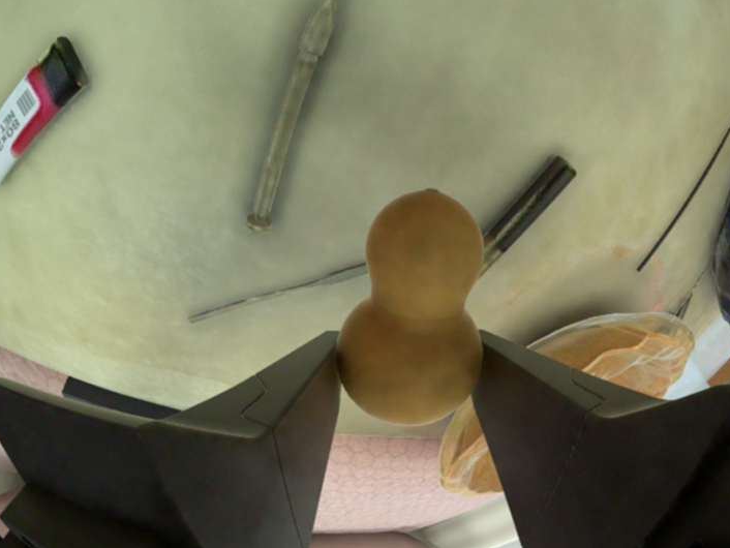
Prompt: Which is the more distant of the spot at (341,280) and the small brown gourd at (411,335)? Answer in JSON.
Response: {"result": "spot at (341,280)"}

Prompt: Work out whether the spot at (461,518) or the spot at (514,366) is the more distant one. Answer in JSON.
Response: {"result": "spot at (461,518)"}

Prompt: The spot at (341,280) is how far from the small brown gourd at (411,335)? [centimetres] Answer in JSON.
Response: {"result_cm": 9.6}

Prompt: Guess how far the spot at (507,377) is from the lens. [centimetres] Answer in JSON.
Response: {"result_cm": 6.4}

